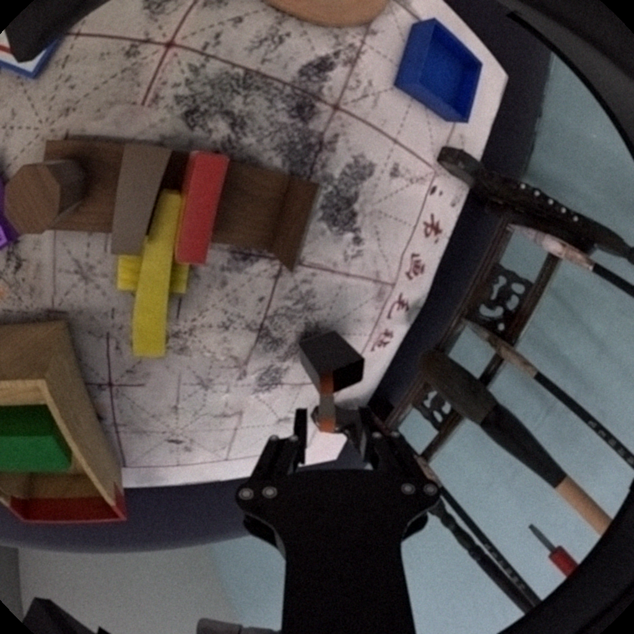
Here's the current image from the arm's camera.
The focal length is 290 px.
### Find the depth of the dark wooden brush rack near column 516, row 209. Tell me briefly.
The dark wooden brush rack near column 516, row 209 sits about 181 mm away.

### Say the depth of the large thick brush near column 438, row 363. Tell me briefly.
Close to 202 mm.

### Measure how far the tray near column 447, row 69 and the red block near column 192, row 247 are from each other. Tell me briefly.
I'd say 213 mm.

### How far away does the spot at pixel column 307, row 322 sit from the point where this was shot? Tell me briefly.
I'd say 216 mm.

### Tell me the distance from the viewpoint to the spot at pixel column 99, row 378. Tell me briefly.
Close to 155 mm.

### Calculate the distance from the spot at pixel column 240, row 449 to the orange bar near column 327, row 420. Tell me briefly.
Around 140 mm.

